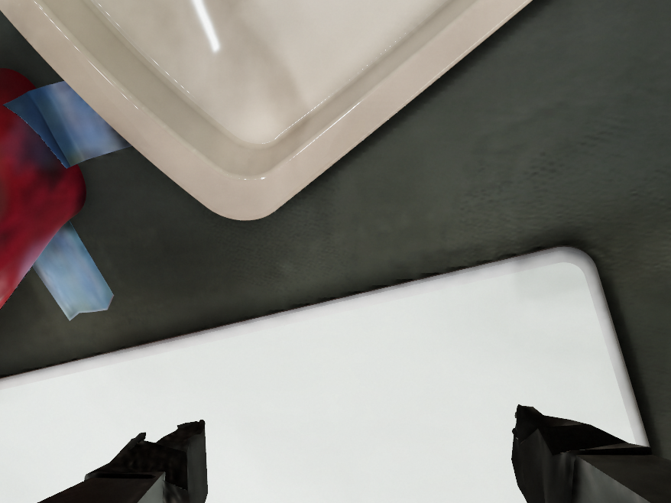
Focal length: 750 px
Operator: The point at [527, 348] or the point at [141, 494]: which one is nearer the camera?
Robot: The point at [141, 494]
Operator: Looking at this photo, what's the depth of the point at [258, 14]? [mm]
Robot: ~197 millimetres
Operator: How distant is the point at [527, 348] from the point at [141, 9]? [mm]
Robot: ~145 millimetres
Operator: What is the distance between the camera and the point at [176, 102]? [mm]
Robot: ~212 millimetres
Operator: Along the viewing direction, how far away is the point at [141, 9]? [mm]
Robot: ~205 millimetres
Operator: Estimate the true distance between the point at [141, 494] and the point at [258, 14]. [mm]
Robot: ~134 millimetres
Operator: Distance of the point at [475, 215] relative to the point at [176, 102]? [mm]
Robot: ~91 millimetres
